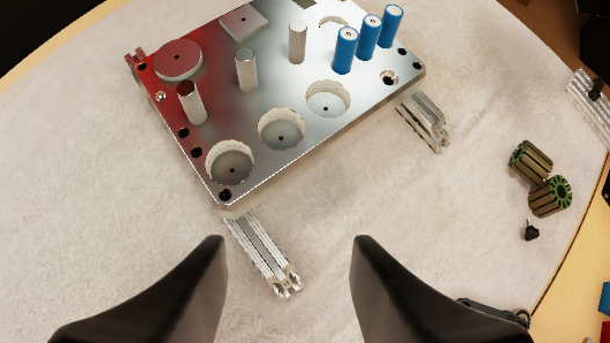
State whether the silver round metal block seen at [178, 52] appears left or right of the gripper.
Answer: Left
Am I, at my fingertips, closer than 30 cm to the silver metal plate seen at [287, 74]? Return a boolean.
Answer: True
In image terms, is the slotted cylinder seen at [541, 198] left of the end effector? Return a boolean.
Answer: False
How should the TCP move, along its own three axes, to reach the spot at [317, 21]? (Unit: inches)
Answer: 1.3 in right, 3.8 in up, 10.3 in forward
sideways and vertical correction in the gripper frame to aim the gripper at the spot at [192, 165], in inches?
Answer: 3.0 in left, 0.9 in down
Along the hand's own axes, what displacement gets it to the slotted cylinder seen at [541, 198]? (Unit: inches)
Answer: 11.2 in right, 2.7 in down, 6.6 in forward
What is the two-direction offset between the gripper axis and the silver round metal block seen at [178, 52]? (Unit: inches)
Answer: 4.1 in left, 2.6 in up
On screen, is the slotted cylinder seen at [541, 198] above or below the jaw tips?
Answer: Above
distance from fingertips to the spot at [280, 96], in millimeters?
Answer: 200 mm
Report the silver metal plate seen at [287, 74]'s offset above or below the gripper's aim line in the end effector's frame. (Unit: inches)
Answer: 1.7 in up
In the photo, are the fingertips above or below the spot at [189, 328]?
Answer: Above
